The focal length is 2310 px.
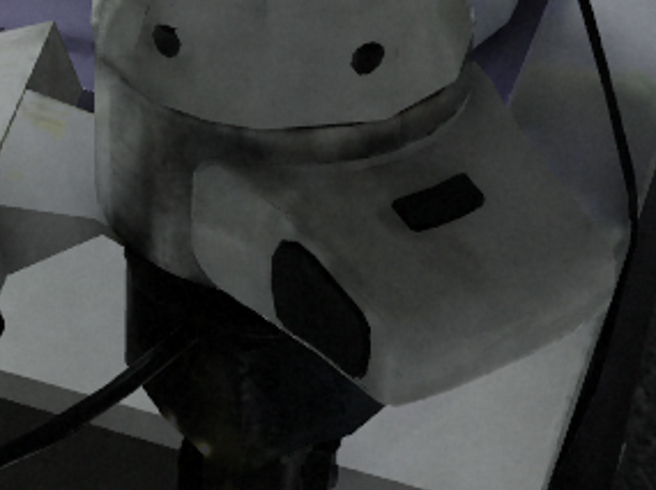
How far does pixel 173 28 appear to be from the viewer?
495mm

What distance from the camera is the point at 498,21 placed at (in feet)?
3.849

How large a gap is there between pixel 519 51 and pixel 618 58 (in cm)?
5.5

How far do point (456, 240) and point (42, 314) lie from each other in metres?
0.577

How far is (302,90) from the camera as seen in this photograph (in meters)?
0.493

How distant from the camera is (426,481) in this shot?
996 mm

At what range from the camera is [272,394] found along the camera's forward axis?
1.804 feet

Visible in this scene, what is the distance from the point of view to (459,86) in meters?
0.521

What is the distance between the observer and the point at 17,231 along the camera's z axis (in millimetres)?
547

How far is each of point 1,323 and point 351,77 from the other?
0.117 meters

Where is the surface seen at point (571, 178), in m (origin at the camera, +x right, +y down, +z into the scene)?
(0.119, -0.032, 1.129)

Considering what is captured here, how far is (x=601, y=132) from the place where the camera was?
1153 mm

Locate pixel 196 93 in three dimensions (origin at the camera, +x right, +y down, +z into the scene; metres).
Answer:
(-0.028, -0.033, 0.497)

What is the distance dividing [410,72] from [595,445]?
4.055 ft

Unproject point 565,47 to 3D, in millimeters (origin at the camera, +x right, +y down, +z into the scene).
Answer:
(122, -102, 1196)

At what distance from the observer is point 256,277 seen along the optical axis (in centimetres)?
51.0
